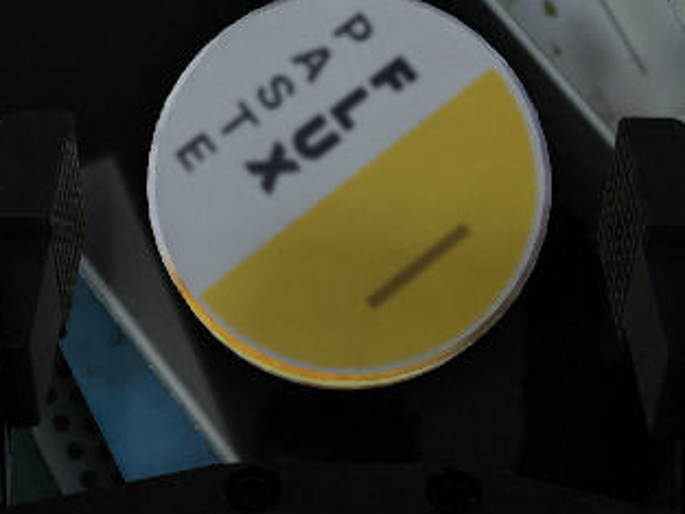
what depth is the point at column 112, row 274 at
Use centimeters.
18.6 cm
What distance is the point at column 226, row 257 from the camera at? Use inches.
6.7 in
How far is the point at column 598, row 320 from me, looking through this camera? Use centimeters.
18.7 cm
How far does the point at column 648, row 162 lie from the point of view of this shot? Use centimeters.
15.4 cm
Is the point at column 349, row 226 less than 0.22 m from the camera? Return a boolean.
true
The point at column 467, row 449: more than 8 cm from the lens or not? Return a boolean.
true
